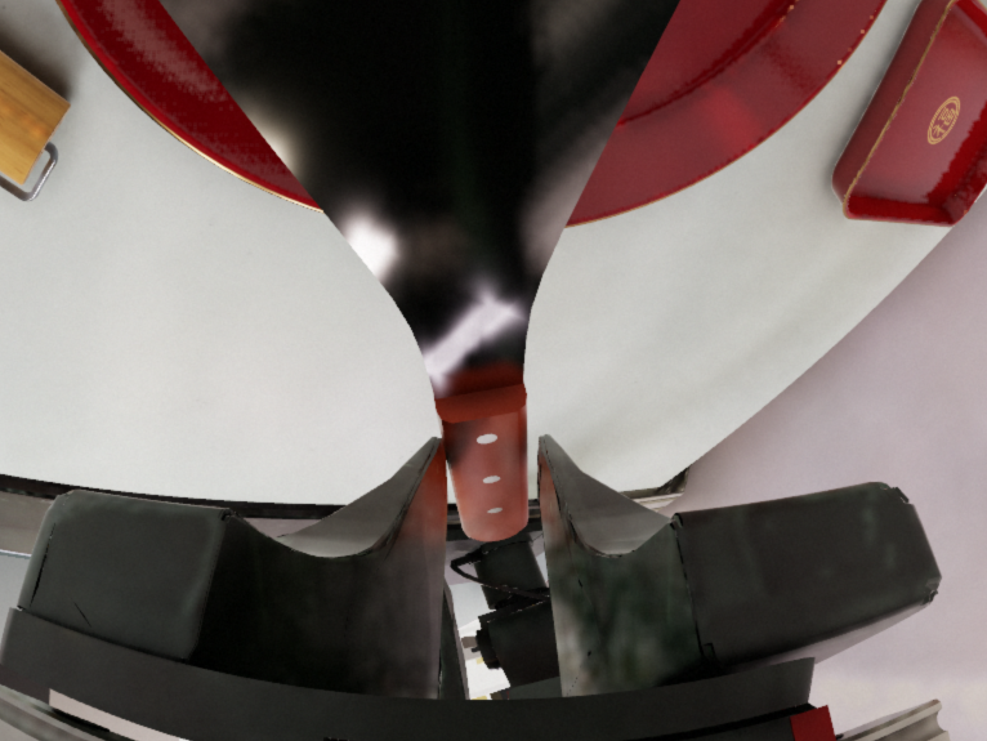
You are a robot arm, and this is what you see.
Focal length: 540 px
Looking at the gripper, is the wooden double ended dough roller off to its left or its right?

Left.

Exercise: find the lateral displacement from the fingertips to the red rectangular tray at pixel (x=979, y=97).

Right 377 millimetres.

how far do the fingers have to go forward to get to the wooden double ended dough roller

Around 35 millimetres.

